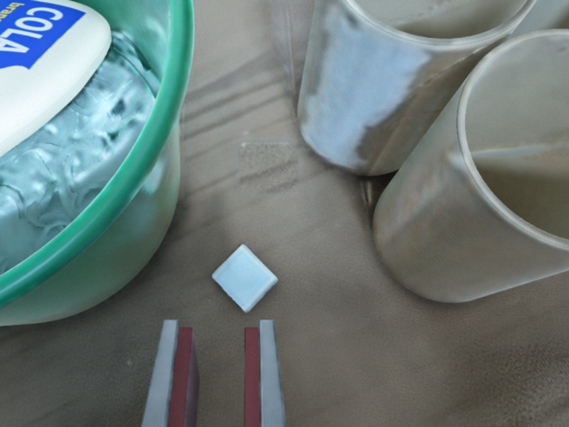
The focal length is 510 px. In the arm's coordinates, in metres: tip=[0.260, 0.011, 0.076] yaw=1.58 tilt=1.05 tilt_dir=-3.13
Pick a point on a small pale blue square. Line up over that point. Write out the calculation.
Small pale blue square: at (235, 279)
Where the gripper would land: (234, 359)
Offset right in the picture ~ 0.000 m
Offset up in the picture ~ 0.032 m
Picture right, in the arm's axes = (cos(yaw), sin(yaw)) = (cos(1.58), sin(1.58)) = (-0.009, 1.000)
Picture up, in the arm's axes = (-sin(yaw), cos(yaw)) = (-1.000, -0.009)
Move = offset right * picture right + offset up * picture up = 0.000 * (-0.009, 1.000) + 0.032 * (-1.000, -0.009) = (-0.032, 0.000) m
Target = tip + move = (0.260, 0.011) + (-0.032, 0.000) = (0.228, 0.011) m
Distance to move = sqrt((-0.032)**2 + 0.000**2) = 0.032 m
Lined up before moving (within 0.02 m)? 0.032 >= 0.02, so no
